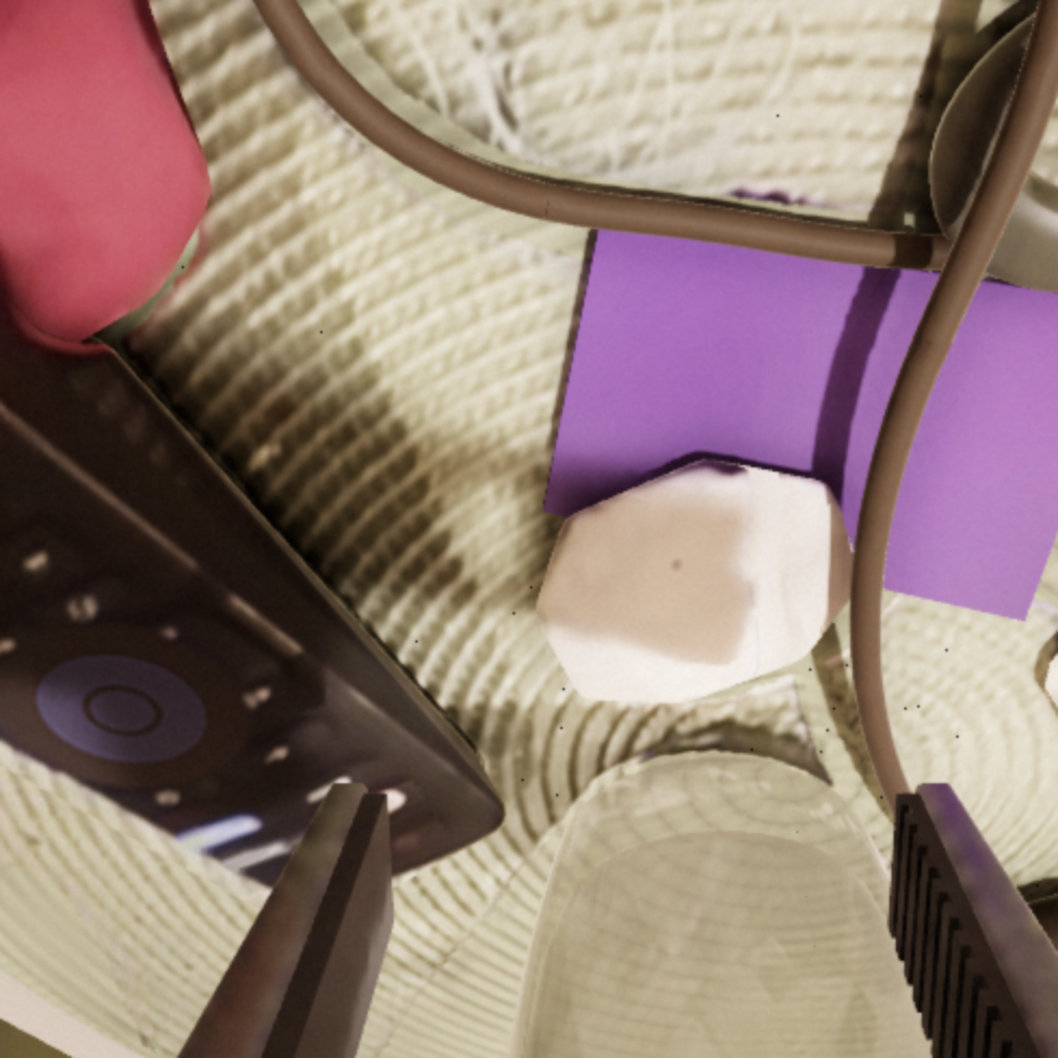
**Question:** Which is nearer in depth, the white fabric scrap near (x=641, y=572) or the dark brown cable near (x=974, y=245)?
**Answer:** The dark brown cable.

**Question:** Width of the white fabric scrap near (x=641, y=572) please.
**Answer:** Approximately 0.059 m.

